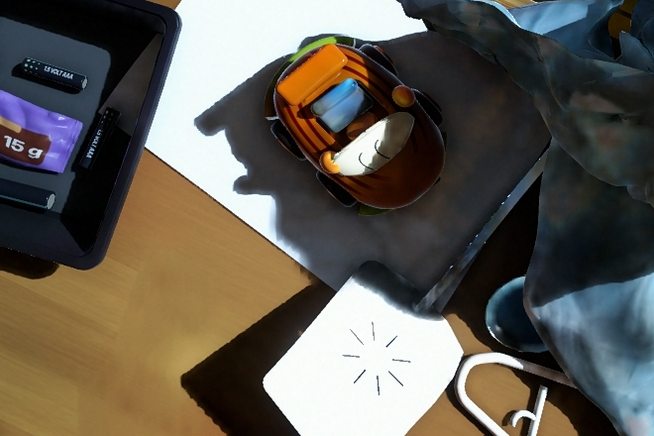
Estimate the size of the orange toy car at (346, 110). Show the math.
Actual span ≈ 12.2 cm
Edge pixels: (292, 55), (426, 191)
Span in pixels = √((426 − 292)² + (191 − 55)²) = 191 px
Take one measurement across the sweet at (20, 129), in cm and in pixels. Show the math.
Actual span ≈ 4.2 cm
Edge pixels: (8, 161), (31, 103)
Span in pixels = √((31 − 8)² + (161 − 103)²) = 62 px
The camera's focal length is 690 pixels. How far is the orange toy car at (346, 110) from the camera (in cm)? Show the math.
Depth = focal length × actual span / span in pixels = 690 × 12.2 / 191 = 44.1 cm
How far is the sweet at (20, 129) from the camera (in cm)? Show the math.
Depth = focal length × actual span / span in pixels = 690 × 4.2 / 62 = 46.7 cm
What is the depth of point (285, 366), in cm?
41.0
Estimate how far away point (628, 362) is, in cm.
41.3
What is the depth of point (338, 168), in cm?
41.1
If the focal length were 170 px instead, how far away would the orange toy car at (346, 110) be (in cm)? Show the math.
Depth = focal length × actual span / span in pixels = 170 × 12.2 / 191 = 10.9 cm
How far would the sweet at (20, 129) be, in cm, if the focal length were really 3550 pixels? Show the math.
Depth = focal length × actual span / span in pixels = 3550 × 4.2 / 62 = 240.5 cm
